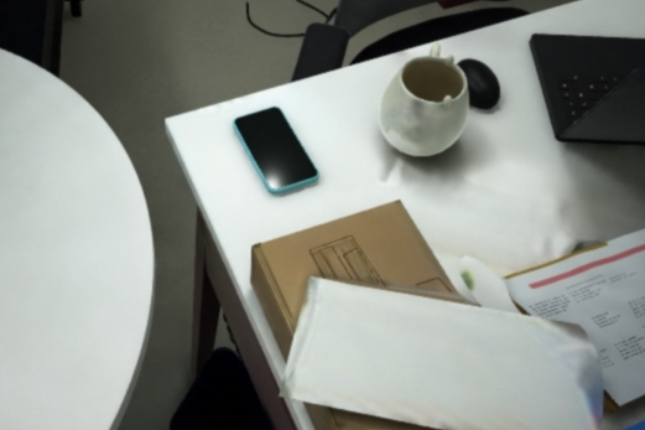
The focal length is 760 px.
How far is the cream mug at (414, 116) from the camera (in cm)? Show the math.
True span ≈ 12.7 cm
Endpoints: (389, 142), (461, 70)
Span in the image = √((461 - 389)² + (142 - 70)²) = 102 px
Depth = focal length × true span / span in the image = 760 × 12.7 / 102 = 94.6 cm
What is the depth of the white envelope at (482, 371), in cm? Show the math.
True span ≈ 29.3 cm
Endpoints: (294, 334), (604, 396)
Span in the image = √((604 - 294)² + (396 - 334)²) = 316 px
Depth = focal length × true span / span in the image = 760 × 29.3 / 316 = 70.5 cm
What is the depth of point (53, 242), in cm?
90.5
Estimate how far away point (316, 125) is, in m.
1.034
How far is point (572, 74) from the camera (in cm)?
108.6
